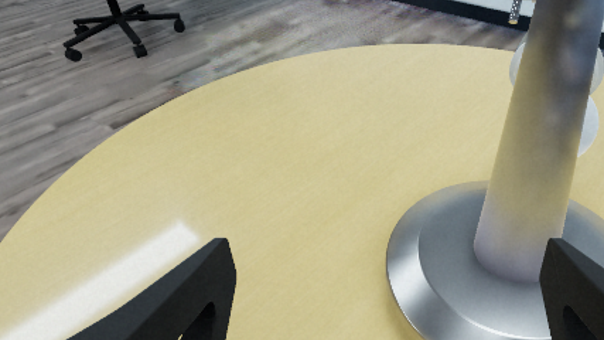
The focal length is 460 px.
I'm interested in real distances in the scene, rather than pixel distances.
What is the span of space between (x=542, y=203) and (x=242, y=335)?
0.184m

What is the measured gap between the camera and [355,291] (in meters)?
0.291

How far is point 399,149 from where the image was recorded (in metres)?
0.400

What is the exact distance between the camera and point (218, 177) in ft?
1.316

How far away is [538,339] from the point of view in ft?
0.718

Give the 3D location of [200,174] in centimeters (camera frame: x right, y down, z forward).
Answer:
(-8.5, 0.4, 40.7)

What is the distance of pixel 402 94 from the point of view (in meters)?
0.473

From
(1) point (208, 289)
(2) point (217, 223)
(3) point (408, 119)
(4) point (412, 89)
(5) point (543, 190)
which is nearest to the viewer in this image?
(1) point (208, 289)

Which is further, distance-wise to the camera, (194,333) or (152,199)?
(152,199)

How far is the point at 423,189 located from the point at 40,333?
10.63 inches

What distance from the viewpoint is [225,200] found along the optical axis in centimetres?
37.7

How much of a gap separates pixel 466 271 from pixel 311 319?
0.096 meters

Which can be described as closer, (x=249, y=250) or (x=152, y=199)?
(x=249, y=250)

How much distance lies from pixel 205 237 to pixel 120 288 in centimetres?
6.2

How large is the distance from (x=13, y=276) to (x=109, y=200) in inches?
3.21

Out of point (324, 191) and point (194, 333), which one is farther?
point (324, 191)

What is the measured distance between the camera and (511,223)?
225 millimetres

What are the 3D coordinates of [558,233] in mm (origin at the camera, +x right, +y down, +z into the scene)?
(134, 33, 227)

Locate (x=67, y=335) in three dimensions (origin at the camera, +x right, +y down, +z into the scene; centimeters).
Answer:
(-13.8, 9.8, 30.0)

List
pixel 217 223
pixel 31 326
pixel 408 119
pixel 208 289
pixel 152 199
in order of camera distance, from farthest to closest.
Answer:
1. pixel 408 119
2. pixel 152 199
3. pixel 217 223
4. pixel 31 326
5. pixel 208 289

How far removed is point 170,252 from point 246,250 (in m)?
0.054

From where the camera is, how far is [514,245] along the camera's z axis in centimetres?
23.1

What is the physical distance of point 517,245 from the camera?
0.756 feet
